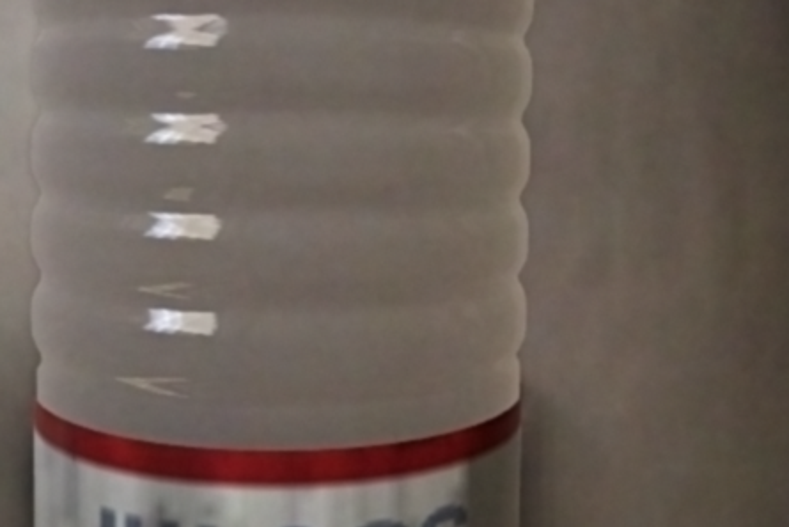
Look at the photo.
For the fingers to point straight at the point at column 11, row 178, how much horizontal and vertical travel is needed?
Left by 0.038 metres, then up by 0.015 metres.
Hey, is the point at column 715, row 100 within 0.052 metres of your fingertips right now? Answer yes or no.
No.
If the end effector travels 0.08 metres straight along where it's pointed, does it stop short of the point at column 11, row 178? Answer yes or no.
No.
